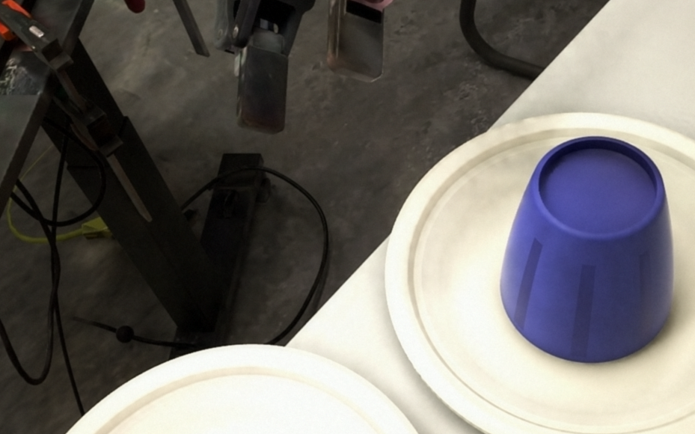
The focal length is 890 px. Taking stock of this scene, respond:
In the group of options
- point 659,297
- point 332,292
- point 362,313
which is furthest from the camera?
point 332,292

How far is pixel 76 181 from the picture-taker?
3.464 feet

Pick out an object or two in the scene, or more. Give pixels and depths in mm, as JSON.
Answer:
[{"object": "dark blue plastic cup", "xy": [613, 233], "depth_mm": 327}]

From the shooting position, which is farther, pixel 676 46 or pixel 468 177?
pixel 676 46

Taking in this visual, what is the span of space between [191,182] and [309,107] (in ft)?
0.863

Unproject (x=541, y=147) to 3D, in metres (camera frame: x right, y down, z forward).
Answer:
(0.097, -0.035, 0.440)

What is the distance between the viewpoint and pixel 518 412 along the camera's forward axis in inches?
14.46

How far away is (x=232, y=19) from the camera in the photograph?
42.0 cm

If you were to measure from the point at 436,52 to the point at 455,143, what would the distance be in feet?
0.752

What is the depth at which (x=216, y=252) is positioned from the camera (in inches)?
56.79

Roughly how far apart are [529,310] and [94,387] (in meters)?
1.170

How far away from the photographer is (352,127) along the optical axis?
1637 mm

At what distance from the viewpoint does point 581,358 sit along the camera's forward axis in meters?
0.381

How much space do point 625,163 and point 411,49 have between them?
4.620ft

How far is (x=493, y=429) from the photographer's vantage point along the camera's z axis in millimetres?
360

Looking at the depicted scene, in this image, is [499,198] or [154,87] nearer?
[499,198]

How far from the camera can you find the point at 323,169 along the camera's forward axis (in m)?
1.593

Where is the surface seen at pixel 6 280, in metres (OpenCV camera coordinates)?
(-0.592, 0.111, 1.566)
